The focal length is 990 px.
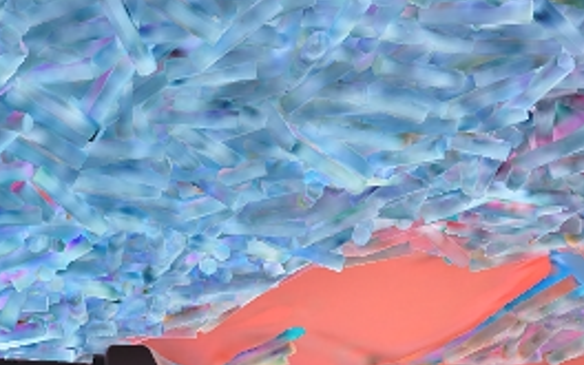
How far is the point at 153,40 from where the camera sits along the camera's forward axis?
12.2 centimetres

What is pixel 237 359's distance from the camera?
191mm

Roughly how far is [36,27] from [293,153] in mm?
40

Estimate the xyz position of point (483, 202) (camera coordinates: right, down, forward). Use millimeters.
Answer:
(28, 3, 153)

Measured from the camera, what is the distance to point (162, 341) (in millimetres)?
185

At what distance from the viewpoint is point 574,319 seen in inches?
7.35

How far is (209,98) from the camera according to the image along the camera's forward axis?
13.1 cm

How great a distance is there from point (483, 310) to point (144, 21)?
0.311ft

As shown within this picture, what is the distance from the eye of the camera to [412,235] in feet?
0.540

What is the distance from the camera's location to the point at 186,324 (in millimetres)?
177

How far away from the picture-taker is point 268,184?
14.2 cm

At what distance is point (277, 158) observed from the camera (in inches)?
5.51

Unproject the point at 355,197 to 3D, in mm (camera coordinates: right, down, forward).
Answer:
(9, 2, 152)

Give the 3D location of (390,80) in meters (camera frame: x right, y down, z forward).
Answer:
(0.012, -0.013, 0.133)
